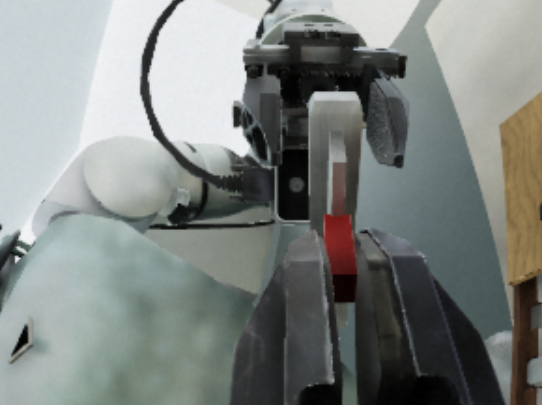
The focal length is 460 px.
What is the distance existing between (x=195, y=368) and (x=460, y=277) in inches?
59.24

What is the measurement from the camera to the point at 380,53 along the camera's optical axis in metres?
0.21

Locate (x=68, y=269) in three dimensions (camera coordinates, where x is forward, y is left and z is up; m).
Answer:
(0.227, 0.109, -0.034)

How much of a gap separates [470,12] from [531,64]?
20.4 centimetres

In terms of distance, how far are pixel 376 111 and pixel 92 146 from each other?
8.47 inches

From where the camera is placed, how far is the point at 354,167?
0.11 m

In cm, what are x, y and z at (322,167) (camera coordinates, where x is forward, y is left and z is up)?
(10.7, -1.2, 0.8)

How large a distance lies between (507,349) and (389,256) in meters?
0.38

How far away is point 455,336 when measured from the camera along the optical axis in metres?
0.06

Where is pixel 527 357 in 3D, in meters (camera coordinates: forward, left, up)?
(0.181, -0.120, -0.072)

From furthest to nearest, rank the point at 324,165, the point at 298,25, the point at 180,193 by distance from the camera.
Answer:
1. the point at 180,193
2. the point at 298,25
3. the point at 324,165

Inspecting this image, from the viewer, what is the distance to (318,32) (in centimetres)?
19.8

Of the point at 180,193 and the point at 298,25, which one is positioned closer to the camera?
the point at 298,25

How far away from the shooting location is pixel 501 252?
0.29 m

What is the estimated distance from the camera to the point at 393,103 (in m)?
0.16

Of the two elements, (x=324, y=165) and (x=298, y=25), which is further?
(x=298, y=25)

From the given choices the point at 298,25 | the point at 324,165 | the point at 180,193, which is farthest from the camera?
the point at 180,193

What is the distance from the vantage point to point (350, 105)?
0.10 m

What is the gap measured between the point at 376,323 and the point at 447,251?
1764 mm

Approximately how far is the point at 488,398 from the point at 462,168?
194.3 cm

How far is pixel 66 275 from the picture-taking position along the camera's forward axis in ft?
0.74

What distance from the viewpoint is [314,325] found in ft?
0.20
